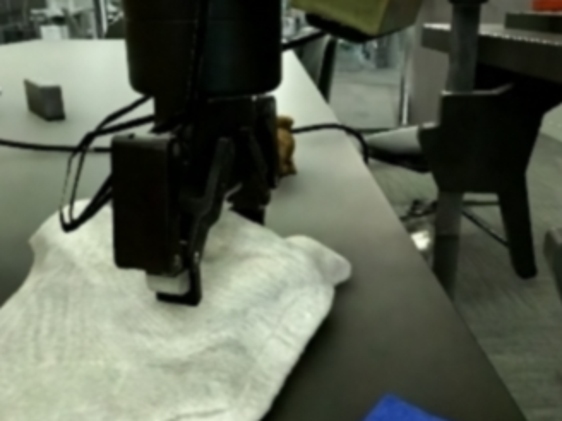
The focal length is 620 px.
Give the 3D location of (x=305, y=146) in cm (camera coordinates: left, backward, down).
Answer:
(-3.2, -78.0, -8.0)

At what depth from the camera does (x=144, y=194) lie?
262 mm

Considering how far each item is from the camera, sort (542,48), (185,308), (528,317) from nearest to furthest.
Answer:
(185,308), (542,48), (528,317)

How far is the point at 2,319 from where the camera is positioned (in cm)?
30.1

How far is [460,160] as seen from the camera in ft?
1.440

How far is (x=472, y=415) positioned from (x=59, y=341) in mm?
186

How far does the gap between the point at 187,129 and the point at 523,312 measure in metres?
1.832

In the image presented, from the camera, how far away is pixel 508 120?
42.7 centimetres

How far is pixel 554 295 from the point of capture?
200.2 cm

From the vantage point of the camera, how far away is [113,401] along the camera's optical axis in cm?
25.3

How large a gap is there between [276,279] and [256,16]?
5.03 inches

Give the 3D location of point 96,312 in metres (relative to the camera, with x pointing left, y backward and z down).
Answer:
(0.087, -0.296, 0.048)

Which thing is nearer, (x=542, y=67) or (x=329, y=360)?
(x=329, y=360)

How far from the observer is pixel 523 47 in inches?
13.78

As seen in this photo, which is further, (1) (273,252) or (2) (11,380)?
(1) (273,252)

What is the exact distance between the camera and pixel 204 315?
0.968ft
